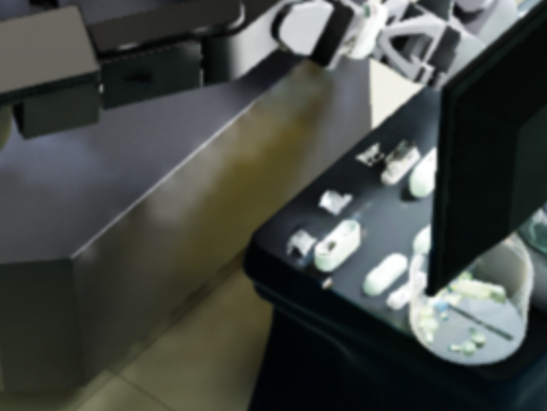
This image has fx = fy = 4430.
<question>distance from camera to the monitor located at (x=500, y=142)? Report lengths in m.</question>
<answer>It's about 4.23 metres away.</answer>
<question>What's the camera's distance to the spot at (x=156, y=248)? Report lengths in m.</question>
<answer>4.77 metres.</answer>
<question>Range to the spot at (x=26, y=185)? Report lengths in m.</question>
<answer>Somewhere near 4.72 metres.</answer>
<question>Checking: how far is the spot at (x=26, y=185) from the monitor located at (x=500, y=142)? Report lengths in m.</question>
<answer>Estimated: 0.68 metres.</answer>
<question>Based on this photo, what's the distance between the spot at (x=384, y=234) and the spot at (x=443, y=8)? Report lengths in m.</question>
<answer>Just about 0.25 metres.</answer>
